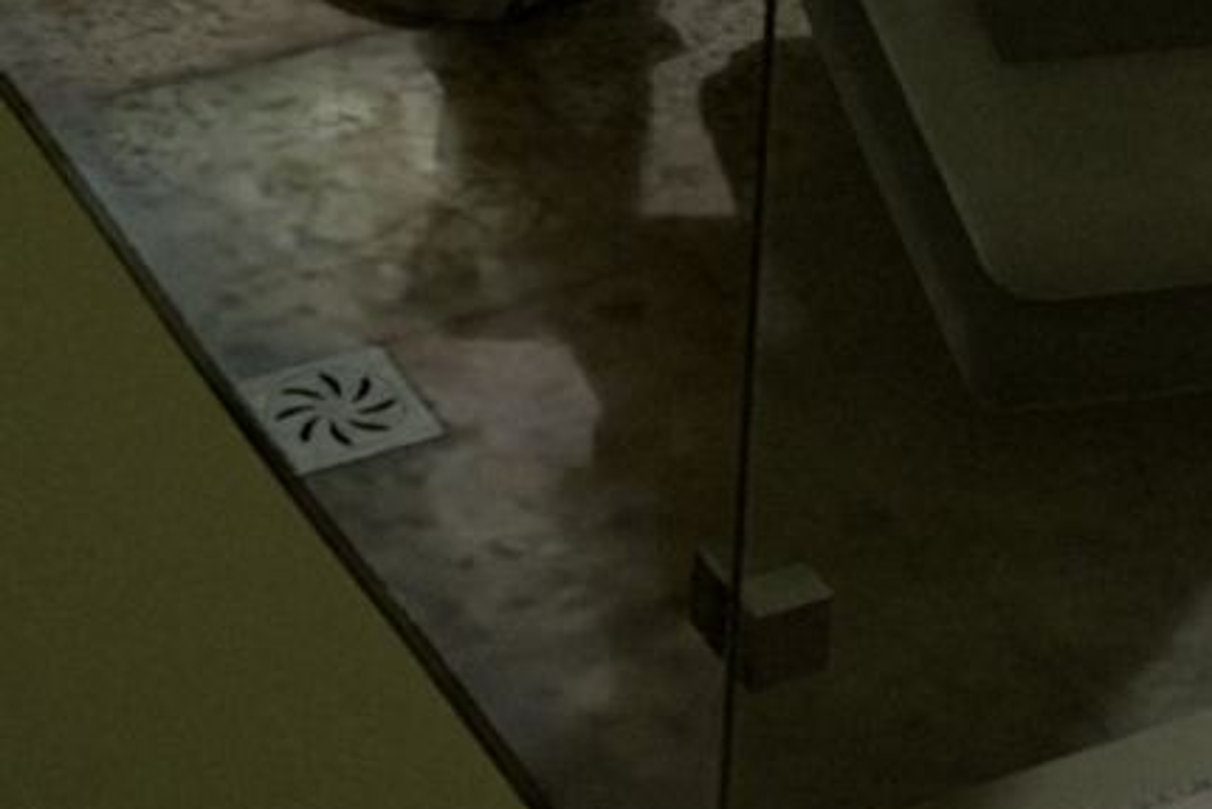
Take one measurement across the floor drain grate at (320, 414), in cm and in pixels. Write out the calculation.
True size ≈ 9.7 cm
Opposite edges: (259, 432), (411, 389)
Size in pixels = √((411 − 259)² + (432 − 389)²) = 158 px
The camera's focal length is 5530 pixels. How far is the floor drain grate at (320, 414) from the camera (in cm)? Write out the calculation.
Depth = focal length × true size / size in pixels = 5530 × 9.7 / 158 = 339.5 cm
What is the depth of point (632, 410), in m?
3.255
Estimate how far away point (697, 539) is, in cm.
315.1
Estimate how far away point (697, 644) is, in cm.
307.3
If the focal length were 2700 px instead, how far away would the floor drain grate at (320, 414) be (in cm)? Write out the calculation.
Depth = focal length × true size / size in pixels = 2700 × 9.7 / 158 = 165.8 cm
